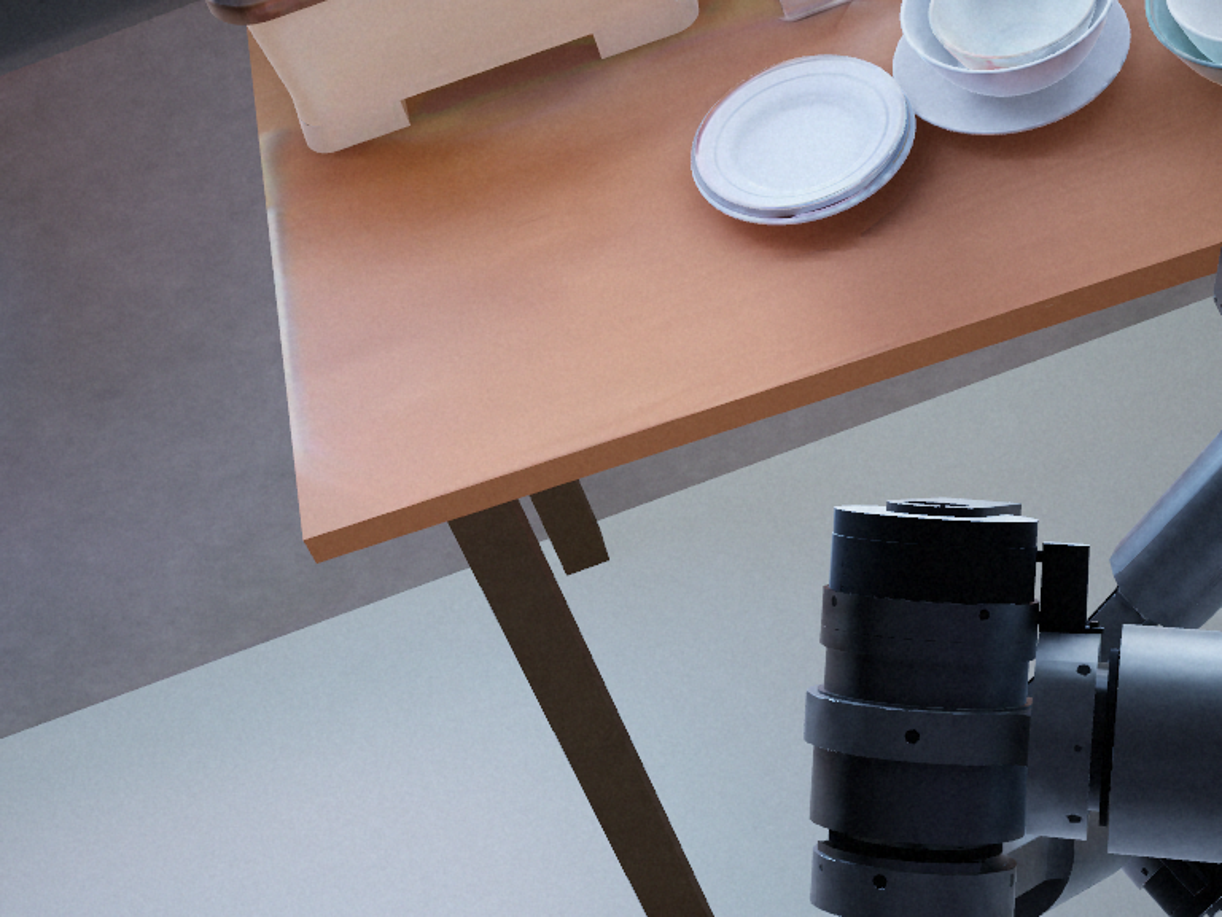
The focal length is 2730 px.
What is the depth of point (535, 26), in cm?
197.1
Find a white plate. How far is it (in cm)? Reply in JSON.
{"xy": [791, 121], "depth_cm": 187.4}
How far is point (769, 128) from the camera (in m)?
1.876
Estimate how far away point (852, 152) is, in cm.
183.7
